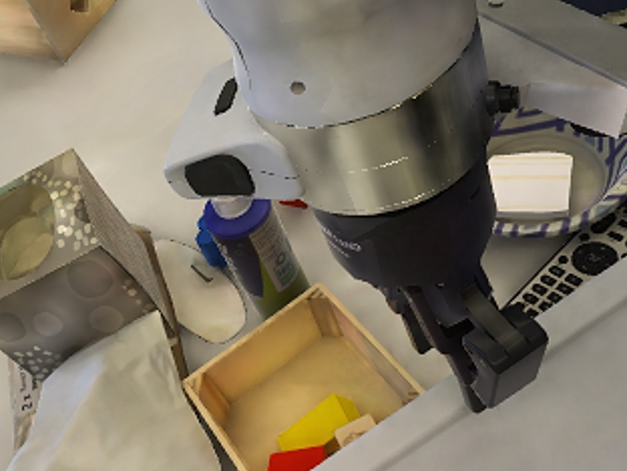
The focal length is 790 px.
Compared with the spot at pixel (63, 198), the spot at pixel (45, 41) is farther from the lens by 43.0 cm.
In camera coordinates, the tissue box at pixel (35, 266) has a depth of 52.7 cm.
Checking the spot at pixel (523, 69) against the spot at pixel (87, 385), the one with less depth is the spot at pixel (523, 69).
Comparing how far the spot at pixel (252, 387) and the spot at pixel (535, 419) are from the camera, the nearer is the spot at pixel (535, 419).
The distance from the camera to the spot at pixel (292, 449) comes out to 58.7 cm.
